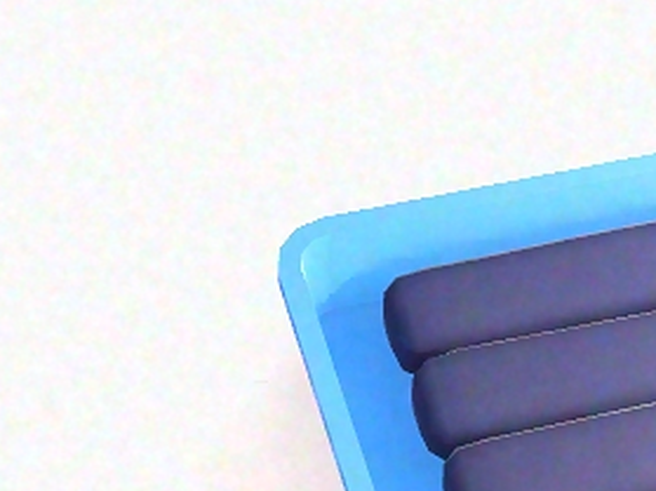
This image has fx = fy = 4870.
Estimate the camera's range to pixel x=344, y=445. Measure in feet. Return JSON.
Answer: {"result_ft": 7.0}
Please tell me the depth of pixel x=537, y=351 as seen from the camera. Measure in feet. Return JSON.
Answer: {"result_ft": 7.2}
Report the depth value at pixel x=607, y=452. Measure in feet. Return JSON.
Answer: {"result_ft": 7.1}
Where along the depth axis is pixel x=302, y=320, counting from the camera, in feet? Return JSON.
Answer: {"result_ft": 7.2}
